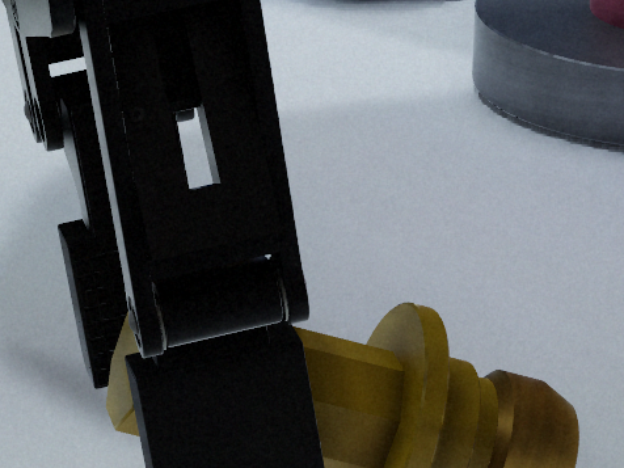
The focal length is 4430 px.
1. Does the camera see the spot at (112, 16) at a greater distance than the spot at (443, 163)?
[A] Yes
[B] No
B
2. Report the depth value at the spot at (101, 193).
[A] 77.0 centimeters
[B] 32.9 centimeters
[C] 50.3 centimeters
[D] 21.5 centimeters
C
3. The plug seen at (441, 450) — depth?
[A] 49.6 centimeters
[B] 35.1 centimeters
A
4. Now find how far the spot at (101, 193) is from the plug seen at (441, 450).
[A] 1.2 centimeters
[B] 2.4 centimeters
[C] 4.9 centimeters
C
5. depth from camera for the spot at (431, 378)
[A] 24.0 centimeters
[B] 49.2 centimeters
B
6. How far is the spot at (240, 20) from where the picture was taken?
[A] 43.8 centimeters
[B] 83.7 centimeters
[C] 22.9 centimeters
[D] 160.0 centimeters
A
